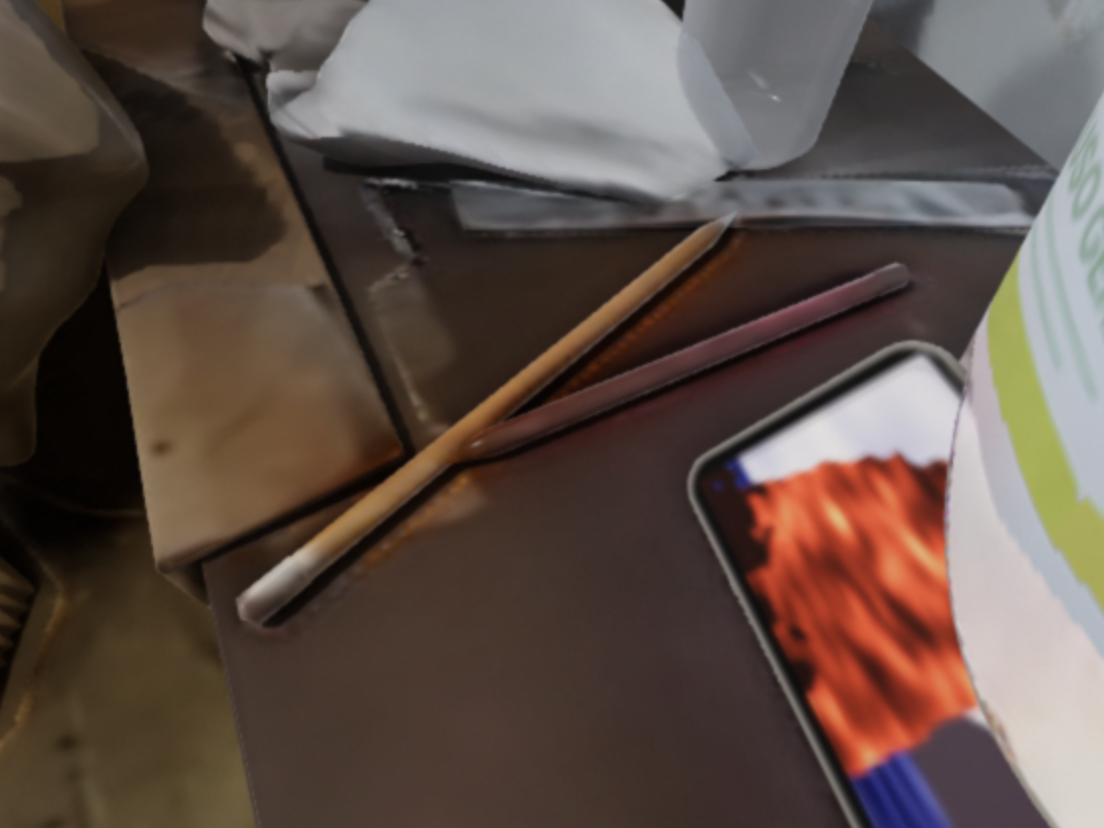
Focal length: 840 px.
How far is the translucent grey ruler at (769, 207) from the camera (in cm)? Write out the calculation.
True span ≈ 20.5 cm
Endpoints: (455, 207), (1026, 207)
Apparent span = 1026 - 455 = 571 px
Distance = focal length × true span / apparent span = 840 × 20.5 / 571 = 30.2 cm
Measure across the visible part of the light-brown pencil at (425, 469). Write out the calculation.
True span ≈ 17.6 cm
Endpoints: (240, 618), (723, 231)
Apparent span = √((723 - 240)² + (618 - 231)²) = 619 px
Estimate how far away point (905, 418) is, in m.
0.183
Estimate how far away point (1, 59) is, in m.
0.191
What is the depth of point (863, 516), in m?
0.183
